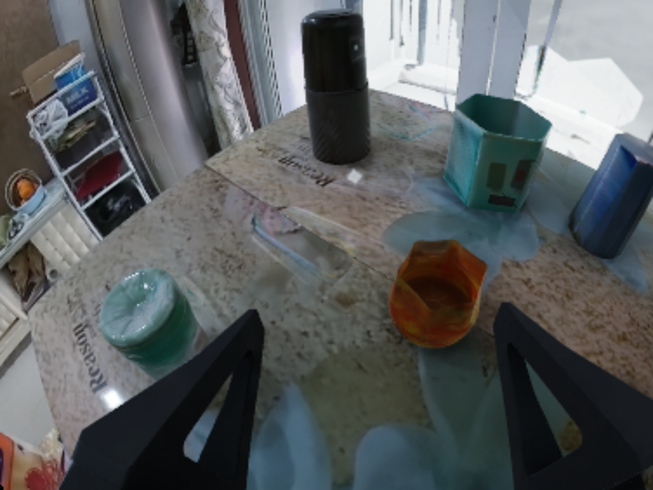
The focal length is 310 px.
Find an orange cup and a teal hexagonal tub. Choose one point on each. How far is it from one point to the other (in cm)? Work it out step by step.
Orange cup: at (440, 285), depth ≈ 25.6 cm
Teal hexagonal tub: at (497, 162), depth ≈ 27.7 cm
Gap across the image ≈ 12.6 cm
Depth gap = 27.7 - 25.6 = 2.1 cm
Distance = √(gap across the image² + depth gap²) = √(12.6² + 2.1²) = 12.8 cm
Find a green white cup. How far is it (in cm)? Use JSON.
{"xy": [158, 318], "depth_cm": 14.6}
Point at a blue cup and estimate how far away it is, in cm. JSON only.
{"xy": [622, 193], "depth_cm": 22.4}
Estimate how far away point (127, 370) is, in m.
0.190
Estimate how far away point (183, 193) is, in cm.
35.0
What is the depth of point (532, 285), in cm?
25.4
